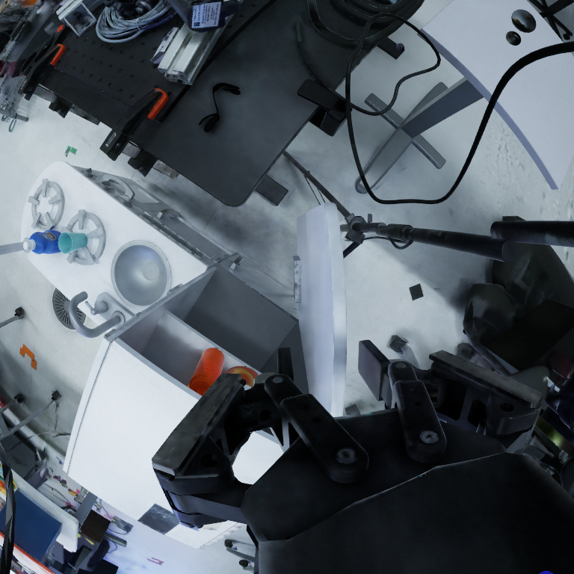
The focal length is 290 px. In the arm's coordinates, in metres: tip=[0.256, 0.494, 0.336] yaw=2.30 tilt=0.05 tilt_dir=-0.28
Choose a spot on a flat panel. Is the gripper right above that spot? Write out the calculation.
Flat panel: pixel (321, 326)
Spot straight below the gripper: (295, 265)
Offset right in the image ≈ 0.008 m
Offset up in the image ≈ -0.007 m
Image right, in the arm's axes = (cos(yaw), sin(yaw)) = (cos(2.30), sin(2.30)) = (-0.666, 0.746)
Image up, in the arm's axes = (-sin(yaw), cos(yaw)) = (-0.746, -0.666)
Move = offset right × image right + offset up × image up = 0.008 × (-0.666, 0.746) + (-0.007) × (-0.746, -0.666) = (0.000, 0.011) m
Goal = tip + move = (0.256, 0.494) + (0.000, 0.011) = (0.256, 0.505) m
Distance to move = √(0.000² + 0.011²) = 0.011 m
Lined up (within 0.02 m)? 0.011 < 0.02, so yes
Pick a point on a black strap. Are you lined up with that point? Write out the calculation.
Black strap: pixel (212, 122)
Spot straight below the gripper: (295, 265)
Offset right in the image ≈ -0.100 m
Offset up in the image ≈ 0.215 m
Image right, in the arm's axes = (cos(yaw), sin(yaw)) = (cos(2.30), sin(2.30)) = (-0.666, 0.746)
Image up, in the arm's axes = (-sin(yaw), cos(yaw)) = (-0.746, -0.666)
Move = offset right × image right + offset up × image up = -0.100 × (-0.666, 0.746) + 0.215 × (-0.746, -0.666) = (-0.094, -0.218) m
Goal = tip + move = (0.256, 0.494) + (-0.094, -0.218) = (0.162, 0.276) m
Distance to move = √((-0.094)² + (-0.218)²) = 0.237 m
Lined up (within 0.02 m)? 0.237 ≥ 0.02, so no
